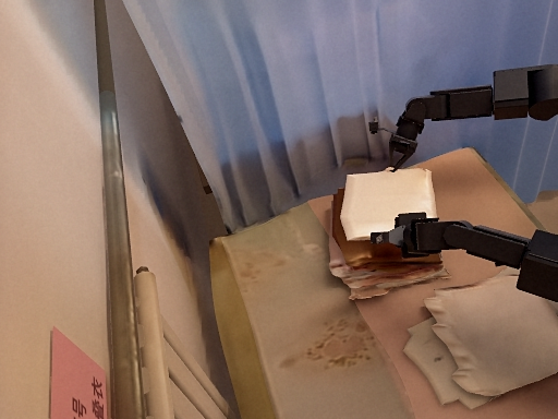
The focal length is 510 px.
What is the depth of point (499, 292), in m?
1.244
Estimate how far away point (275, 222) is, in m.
1.605
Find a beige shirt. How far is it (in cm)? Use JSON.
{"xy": [437, 366], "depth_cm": 119.6}
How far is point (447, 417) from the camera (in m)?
1.128
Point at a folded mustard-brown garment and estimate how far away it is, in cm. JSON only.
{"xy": [380, 268], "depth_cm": 133.4}
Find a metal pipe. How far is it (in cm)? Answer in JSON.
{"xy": [130, 355], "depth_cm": 74.8}
